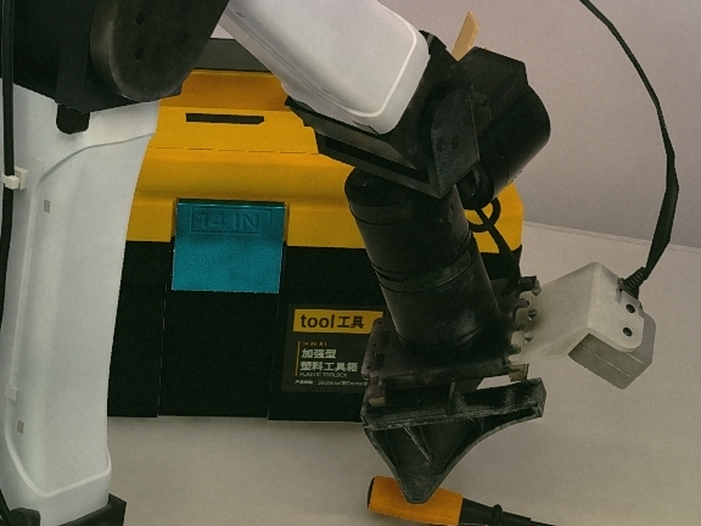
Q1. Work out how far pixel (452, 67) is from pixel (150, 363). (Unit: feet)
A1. 1.1

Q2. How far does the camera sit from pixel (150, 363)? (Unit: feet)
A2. 4.6

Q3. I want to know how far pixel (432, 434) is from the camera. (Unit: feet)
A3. 4.2

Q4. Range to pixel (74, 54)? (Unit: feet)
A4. 3.0

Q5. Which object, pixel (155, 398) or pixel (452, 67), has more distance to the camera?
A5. pixel (155, 398)

